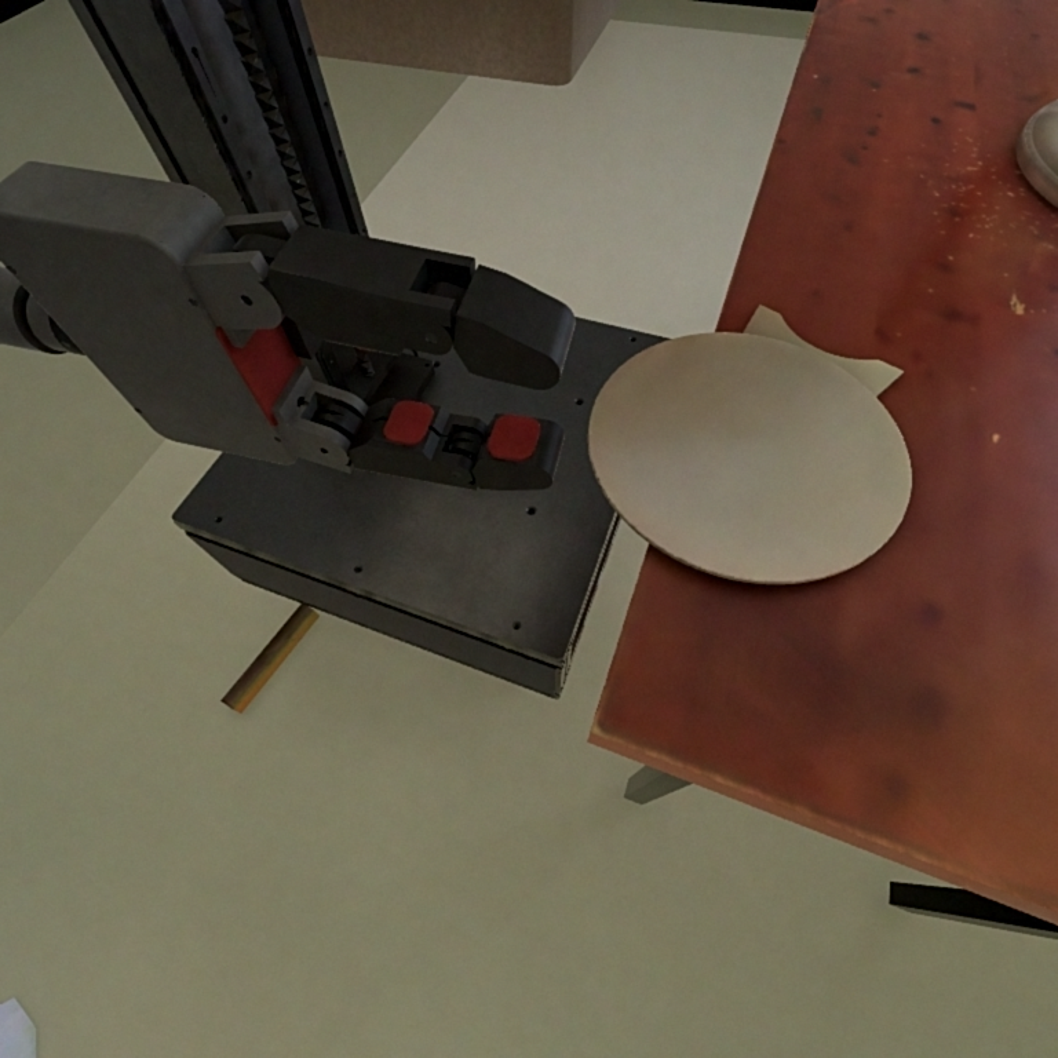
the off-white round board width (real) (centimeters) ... 17.3
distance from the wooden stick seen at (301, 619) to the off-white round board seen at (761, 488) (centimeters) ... 92.5
